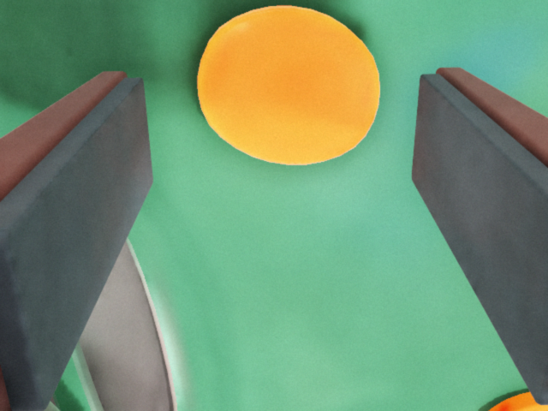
<question>Is it a move to the right to line the TCP up with pixel <186, 16>? Return JSON.</question>
<answer>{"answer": false}</answer>
<question>From the wrist camera's point of view, how high or low is the carrot slice at <258, 78> relative to the gripper's aim, in centimetres? Return JSON. Use signs: + is up.</question>
<answer>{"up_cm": 0.4}</answer>
<question>Is pixel <194, 22> positioned to the left or right of the gripper in this frame? Return JSON.</question>
<answer>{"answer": "left"}</answer>
